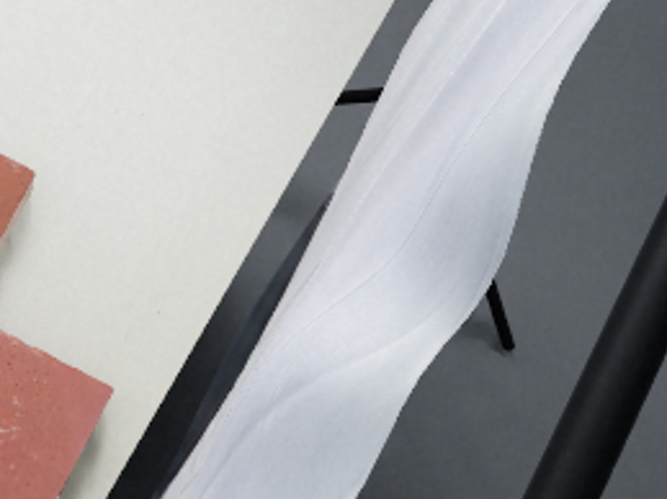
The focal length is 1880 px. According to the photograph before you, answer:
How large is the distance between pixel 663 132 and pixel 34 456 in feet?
4.48

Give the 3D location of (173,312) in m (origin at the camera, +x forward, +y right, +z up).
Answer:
(1.481, -0.126, -0.050)

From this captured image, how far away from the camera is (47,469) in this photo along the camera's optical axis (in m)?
1.36

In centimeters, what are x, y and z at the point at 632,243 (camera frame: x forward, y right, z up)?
(245.9, 38.4, 0.9)

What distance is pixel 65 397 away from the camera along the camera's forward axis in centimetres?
138.5

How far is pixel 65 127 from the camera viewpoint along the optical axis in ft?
4.95

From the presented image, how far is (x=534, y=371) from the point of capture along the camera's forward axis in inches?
93.14

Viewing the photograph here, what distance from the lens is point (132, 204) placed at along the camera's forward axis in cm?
150.2

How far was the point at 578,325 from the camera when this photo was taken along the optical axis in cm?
240.2

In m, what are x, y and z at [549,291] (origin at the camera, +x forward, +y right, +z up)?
(2.407, 0.273, -0.053)

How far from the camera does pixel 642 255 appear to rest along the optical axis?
508 millimetres

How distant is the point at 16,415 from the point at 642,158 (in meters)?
1.32

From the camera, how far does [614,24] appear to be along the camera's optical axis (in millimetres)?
2563

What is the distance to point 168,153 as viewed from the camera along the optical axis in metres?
1.52
